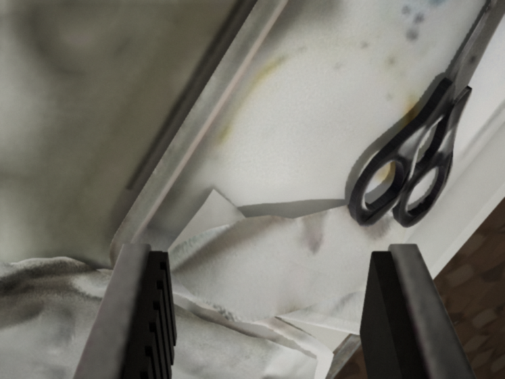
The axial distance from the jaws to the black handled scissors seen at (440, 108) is 18.5 centimeters.
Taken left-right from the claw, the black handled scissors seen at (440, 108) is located 8.7 centimeters to the right.
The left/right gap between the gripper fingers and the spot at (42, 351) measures 9.3 centimeters to the left.
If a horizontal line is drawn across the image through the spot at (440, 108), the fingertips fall below it.
